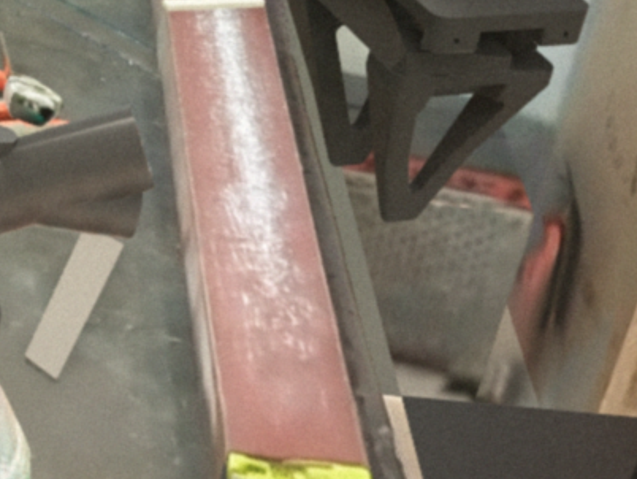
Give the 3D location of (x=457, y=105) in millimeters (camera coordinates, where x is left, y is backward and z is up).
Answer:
(-142, -2107, 137)

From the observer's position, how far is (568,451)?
5.400ft

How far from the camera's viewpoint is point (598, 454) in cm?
165.1

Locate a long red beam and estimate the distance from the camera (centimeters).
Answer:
[279, 294], 80.5 centimeters

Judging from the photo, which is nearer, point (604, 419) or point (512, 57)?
point (512, 57)

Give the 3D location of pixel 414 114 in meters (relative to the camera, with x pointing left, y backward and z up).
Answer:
(-0.033, -0.701, 0.042)

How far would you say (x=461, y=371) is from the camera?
6.711 ft

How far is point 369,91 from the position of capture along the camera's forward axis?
70.5cm

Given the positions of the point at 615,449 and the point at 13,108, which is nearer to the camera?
the point at 13,108

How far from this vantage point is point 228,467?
2.330 ft

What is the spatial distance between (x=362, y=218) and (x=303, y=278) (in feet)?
3.66

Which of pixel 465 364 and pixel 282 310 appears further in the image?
pixel 465 364

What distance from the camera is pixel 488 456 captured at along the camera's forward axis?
5.305 feet

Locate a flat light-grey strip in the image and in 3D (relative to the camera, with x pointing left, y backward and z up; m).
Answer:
(67, 324), at (0.098, -0.801, -0.033)

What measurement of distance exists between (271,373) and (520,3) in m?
0.17

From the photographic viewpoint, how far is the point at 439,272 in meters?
1.98

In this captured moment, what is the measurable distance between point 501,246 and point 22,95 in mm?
1115

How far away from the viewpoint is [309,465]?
71.9cm

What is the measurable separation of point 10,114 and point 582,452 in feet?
2.79
